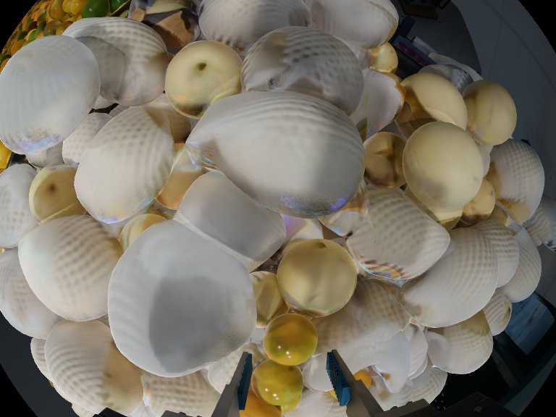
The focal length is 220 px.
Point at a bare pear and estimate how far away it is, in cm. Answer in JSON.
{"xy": [303, 284], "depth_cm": 17.4}
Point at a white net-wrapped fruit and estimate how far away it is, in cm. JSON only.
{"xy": [321, 147], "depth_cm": 10.9}
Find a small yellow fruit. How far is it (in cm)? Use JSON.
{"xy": [284, 339], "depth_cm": 15.4}
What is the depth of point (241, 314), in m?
0.113
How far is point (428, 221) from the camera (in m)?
0.172
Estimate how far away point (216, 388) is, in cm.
16.9
